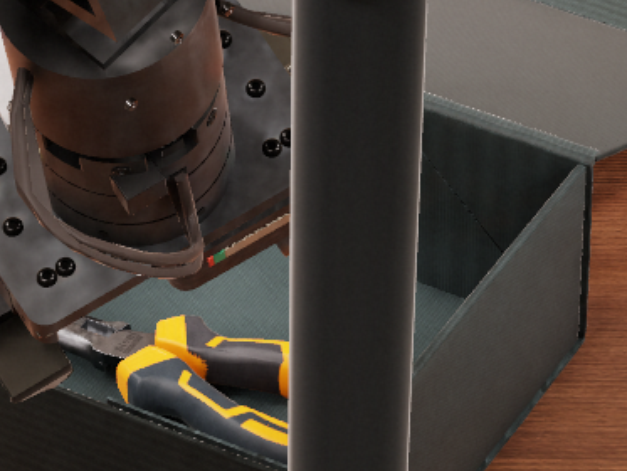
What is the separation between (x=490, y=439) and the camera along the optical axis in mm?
1281

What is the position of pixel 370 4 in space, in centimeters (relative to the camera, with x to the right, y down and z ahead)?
(1.0, -4.2, 69.5)

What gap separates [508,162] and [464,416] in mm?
95

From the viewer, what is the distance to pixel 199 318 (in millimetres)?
1309

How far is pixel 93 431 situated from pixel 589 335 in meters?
0.211

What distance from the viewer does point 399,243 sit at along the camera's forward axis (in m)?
0.742

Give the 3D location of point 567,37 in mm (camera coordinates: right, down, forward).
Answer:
(94, -73, 1427)

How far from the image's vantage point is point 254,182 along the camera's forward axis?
109.2 centimetres

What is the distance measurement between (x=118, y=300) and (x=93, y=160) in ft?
1.018

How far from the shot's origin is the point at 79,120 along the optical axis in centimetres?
101.5

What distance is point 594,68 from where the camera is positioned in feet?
4.563

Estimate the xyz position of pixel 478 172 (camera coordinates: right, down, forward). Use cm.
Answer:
(5.6, -2.1, 130.5)

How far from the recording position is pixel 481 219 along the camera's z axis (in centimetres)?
131.7

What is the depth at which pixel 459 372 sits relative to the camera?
4.052 feet

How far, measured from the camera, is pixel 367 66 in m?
0.706

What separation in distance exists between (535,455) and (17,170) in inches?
13.34
